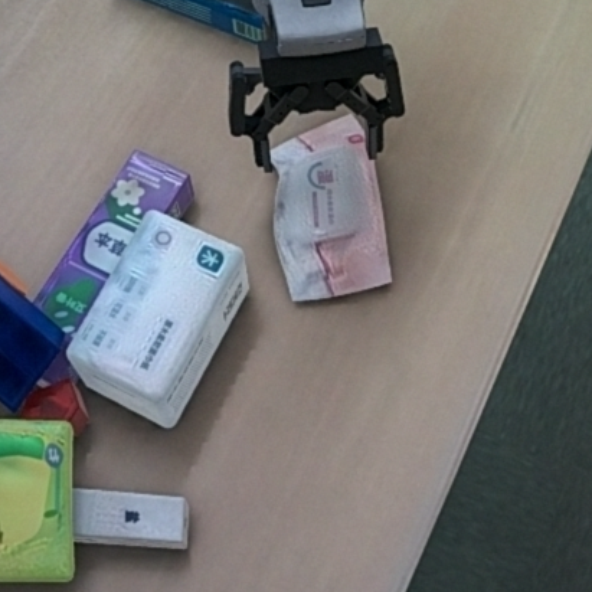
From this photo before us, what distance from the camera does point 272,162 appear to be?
100.0cm

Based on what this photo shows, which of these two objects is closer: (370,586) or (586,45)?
(370,586)

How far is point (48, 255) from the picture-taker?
3.220 ft

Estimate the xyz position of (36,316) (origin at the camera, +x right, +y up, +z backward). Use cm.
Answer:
(-20.9, -1.6, -88.4)

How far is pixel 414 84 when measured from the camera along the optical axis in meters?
1.04

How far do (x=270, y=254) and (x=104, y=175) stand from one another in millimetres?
176

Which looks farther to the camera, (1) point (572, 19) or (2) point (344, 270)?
(1) point (572, 19)

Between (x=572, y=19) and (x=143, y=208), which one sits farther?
(x=572, y=19)

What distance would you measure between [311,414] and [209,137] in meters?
0.29

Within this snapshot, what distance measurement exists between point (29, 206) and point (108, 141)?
0.10 meters

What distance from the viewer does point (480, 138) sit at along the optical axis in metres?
1.01

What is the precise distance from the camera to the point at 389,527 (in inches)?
34.66

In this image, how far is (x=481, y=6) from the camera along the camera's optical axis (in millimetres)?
1074

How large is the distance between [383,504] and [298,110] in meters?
0.33

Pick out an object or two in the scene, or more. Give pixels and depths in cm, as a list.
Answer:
- white tissue pack [180, 294]: 87.7 cm
- white package [136, 510]: 86.2 cm
- pink wet wipes pack [334, 222]: 95.2 cm

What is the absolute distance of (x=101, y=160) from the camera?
101.8cm

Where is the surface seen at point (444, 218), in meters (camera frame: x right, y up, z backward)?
(0.136, 0.071, -0.985)

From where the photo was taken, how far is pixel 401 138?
101.8 centimetres
